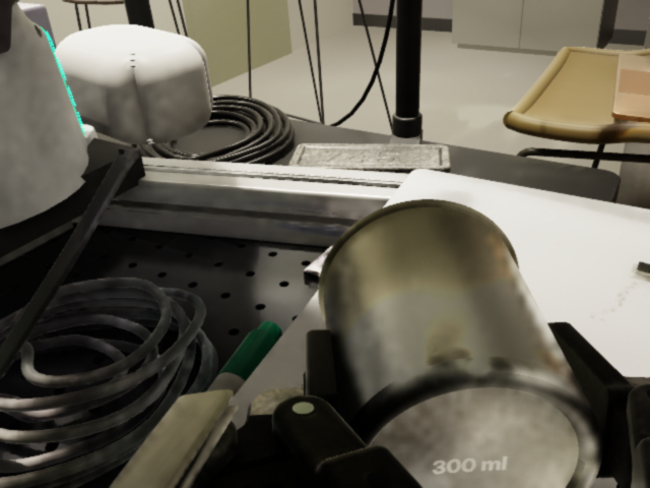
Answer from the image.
**does the grey cable coil at (39, 414) sit further than 27in away from the lens
Yes or no?**
no

**does point (430, 379) sit further than 7in away from the lens
Yes or no?**
no

**does point (578, 431) sit further than 8in away from the lens
Yes or no?**
no

**does the yellow chair at (582, 72) sit further than 20in away from the lens
Yes or no?**
yes

**does point (263, 278) sit further than 30in away from the lens
Yes or no?**
no

**does point (310, 319) sit further than 20in away from the lens
Yes or no?**
no

